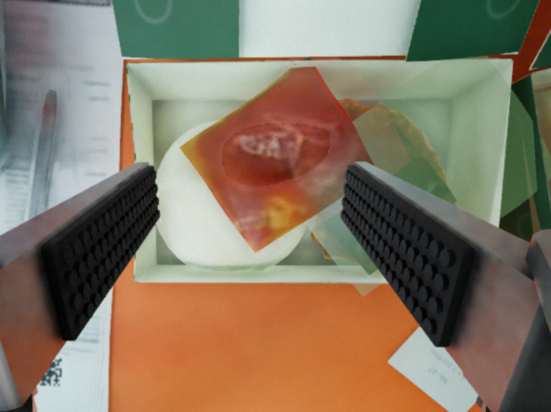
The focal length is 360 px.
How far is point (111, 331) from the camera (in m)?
0.23
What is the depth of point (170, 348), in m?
0.23
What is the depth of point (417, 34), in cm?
14.6
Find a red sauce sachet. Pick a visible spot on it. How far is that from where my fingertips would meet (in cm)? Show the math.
Where the fingertips would meet: pixel (249, 188), depth ~ 13.5 cm
Red sauce sachet: pixel (278, 161), depth ~ 17.1 cm
Ahead = object depth - fingertip depth = 17.1 - 13.5 = 3.6 cm
Right of the fingertips ~ 1.5 cm
Down from the fingertips ~ -1.9 cm
Distance = sqrt(ahead**2 + right**2 + down**2) = sqrt(3.6**2 + 1.5**2 + (-1.9)**2) = 4.3 cm
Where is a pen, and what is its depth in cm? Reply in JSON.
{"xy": [36, 192], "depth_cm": 21.5}
